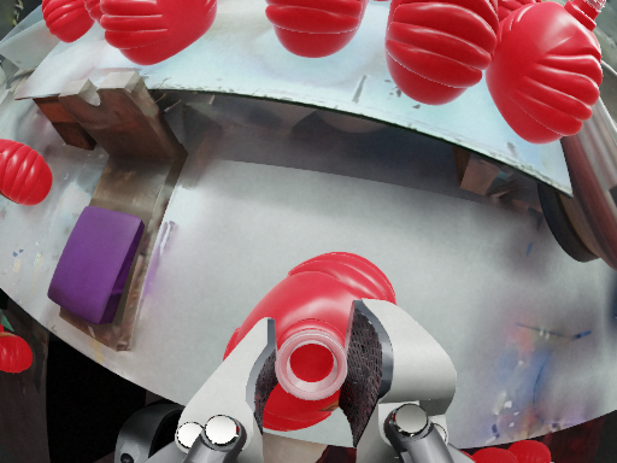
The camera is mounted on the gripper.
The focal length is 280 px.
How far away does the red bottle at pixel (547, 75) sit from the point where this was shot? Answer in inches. 5.2 inches
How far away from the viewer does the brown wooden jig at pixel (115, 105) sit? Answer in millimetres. 198 millimetres
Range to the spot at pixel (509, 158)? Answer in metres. 0.195 metres
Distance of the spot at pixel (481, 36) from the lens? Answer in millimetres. 123 millimetres
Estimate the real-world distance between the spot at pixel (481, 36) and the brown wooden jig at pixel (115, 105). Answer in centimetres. 30.4 centimetres
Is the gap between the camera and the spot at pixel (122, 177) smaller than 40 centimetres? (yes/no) yes
